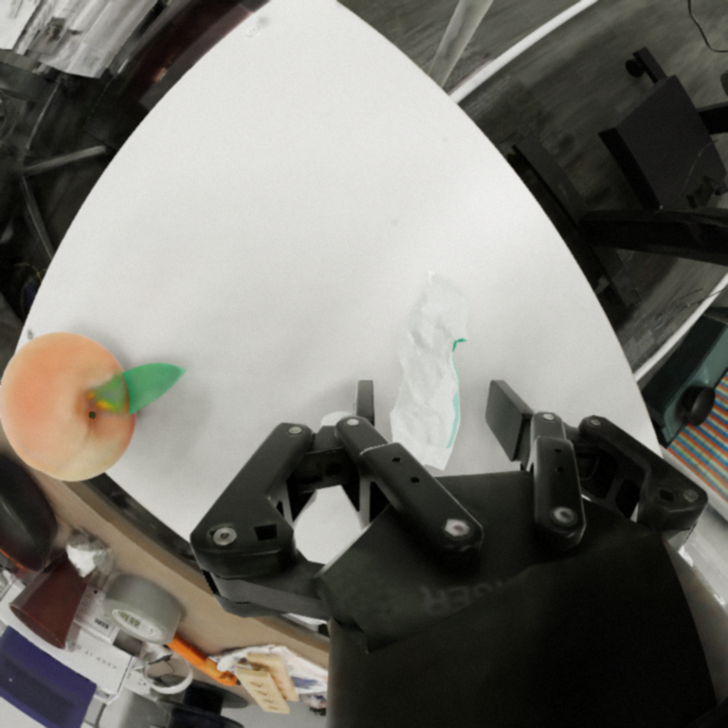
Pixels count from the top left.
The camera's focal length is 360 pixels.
Would the gripper still be short of the spot at (440, 194) after advancing 2 cm in the direction it points?
=> no
Should the end effector go left or right so it's aligned with the grey tape roll located at (153, 609)?
=> left
Which way, and how far, should the hand shift sideways to be centered on the spot at (256, 332)?
=> 8.2 cm left
How much do the fingers need to go left or right to get in line with the spot at (440, 194)?
=> 0.2 cm right
Along the gripper's pointing direction, would the grey tape roll located at (153, 609) lie beyond a 5.4 cm advance?
=> no
Please estimate the fingertips' distance from the spot at (446, 238).
=> approx. 7.3 cm
